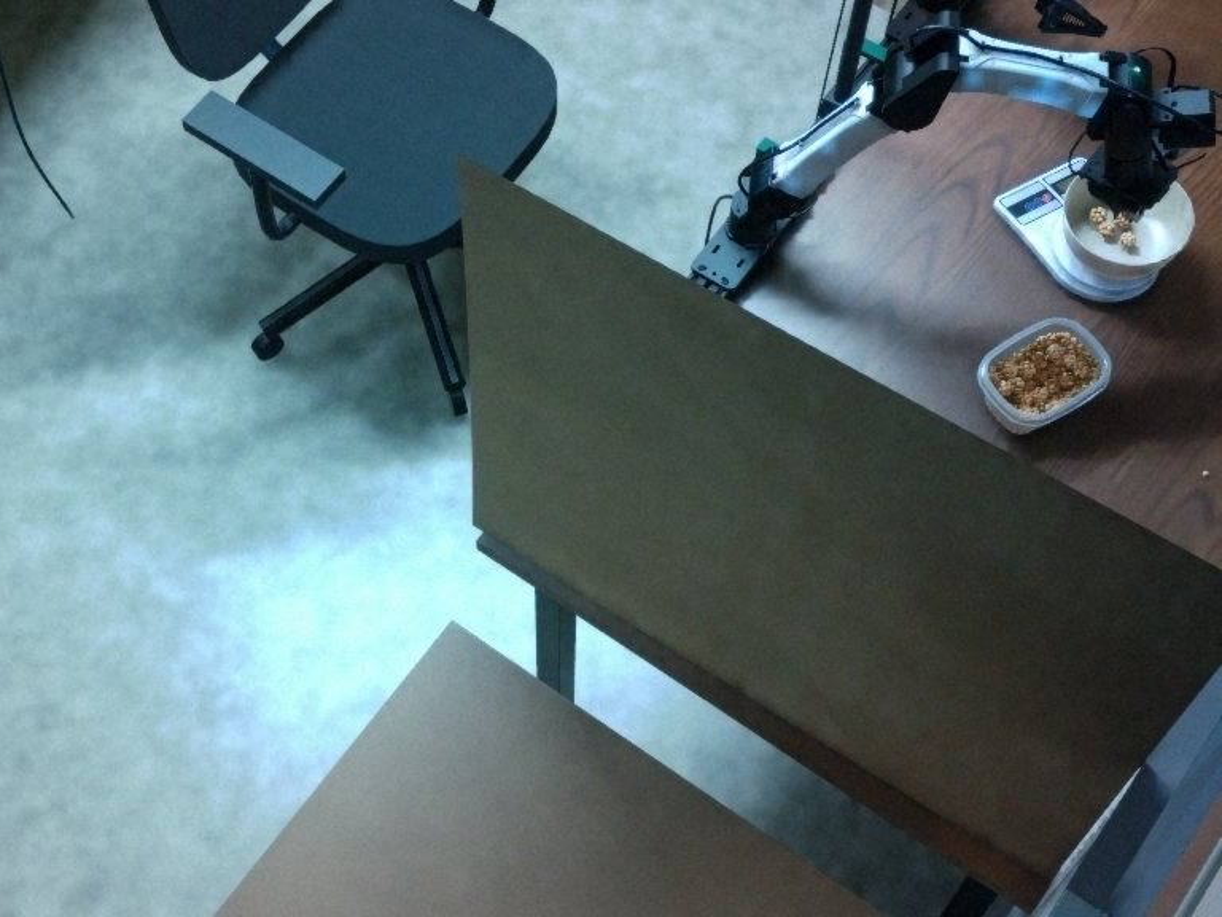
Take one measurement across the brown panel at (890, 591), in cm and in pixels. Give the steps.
True span ~ 81.7 cm
Opposite edges: (469, 360), (1161, 740)
Span in pixels = sqrt((1161 - 469)**2 + (740 - 360)**2) = 789 px
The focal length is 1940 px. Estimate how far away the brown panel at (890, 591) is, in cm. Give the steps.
Distance from the camera = focal length * true span / span in pixels = 1940 * 81.7 / 789 = 200.9 cm
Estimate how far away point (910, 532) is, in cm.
186.6
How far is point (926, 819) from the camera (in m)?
2.297
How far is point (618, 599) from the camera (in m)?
2.409
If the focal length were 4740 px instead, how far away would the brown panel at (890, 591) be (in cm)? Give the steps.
Distance from the camera = focal length * true span / span in pixels = 4740 * 81.7 / 789 = 490.8 cm
